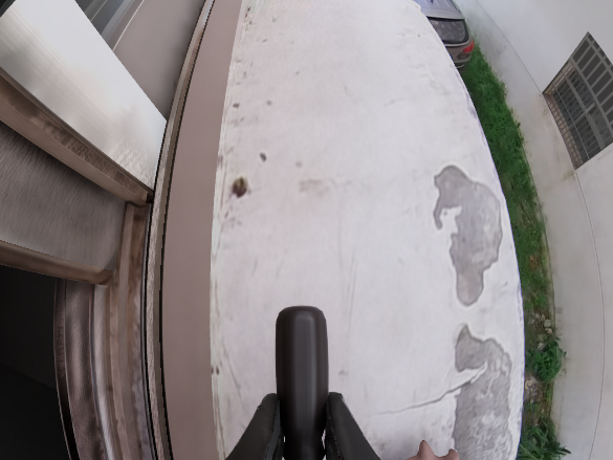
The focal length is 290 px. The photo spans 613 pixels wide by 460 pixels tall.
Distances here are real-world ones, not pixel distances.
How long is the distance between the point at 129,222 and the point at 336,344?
0.418 feet

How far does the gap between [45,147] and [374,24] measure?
27.0cm

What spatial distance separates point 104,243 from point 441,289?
0.591 ft

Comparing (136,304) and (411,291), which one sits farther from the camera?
(411,291)

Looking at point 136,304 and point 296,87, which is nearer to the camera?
point 136,304

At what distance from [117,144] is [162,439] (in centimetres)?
12.3

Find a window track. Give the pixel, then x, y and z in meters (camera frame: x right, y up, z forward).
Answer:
[115,357], at (-0.093, -0.063, 0.109)

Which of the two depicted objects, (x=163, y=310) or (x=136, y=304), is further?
(x=136, y=304)

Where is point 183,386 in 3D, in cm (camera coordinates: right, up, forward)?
(-5.4, -6.9, 10.5)

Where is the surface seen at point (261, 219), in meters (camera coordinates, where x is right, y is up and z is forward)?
(-0.026, 0.006, 0.162)

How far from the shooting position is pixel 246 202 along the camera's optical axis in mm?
165

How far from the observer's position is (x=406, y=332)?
0.143 m

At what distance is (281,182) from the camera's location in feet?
0.552

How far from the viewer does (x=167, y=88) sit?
126mm

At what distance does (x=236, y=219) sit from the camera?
16.2cm

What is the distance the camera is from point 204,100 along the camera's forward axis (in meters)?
0.150

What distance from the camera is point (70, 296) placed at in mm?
104

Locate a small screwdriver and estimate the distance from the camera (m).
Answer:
(293, 334), 0.079 m

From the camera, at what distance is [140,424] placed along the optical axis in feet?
0.344
